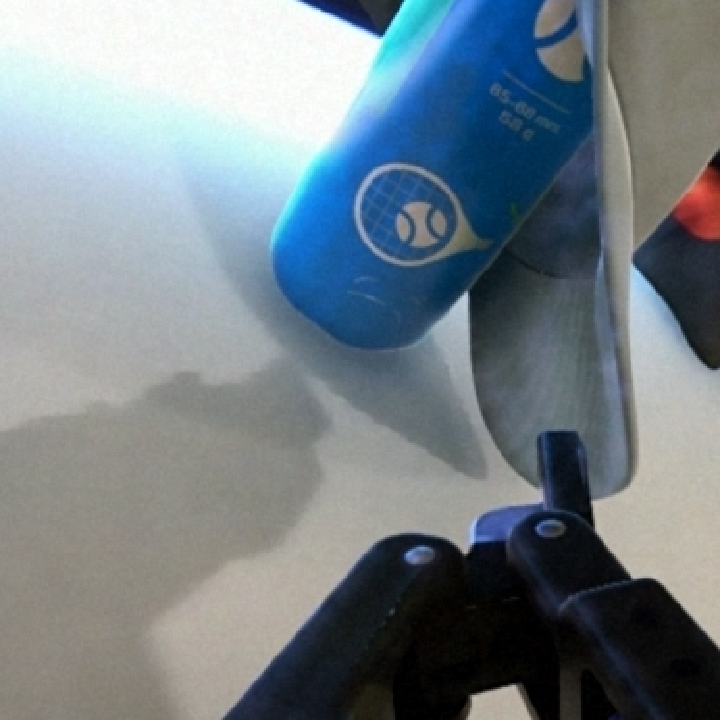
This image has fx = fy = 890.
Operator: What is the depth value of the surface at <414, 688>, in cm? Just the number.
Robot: 11.9
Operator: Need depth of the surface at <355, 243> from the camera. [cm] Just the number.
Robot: 30.4
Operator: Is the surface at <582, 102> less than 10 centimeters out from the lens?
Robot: no
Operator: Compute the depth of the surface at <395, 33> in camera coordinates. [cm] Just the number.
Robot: 28.6
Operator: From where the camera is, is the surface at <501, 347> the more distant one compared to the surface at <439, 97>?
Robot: yes
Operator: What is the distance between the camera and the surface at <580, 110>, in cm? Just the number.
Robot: 27.1
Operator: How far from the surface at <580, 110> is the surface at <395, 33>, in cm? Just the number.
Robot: 6.3
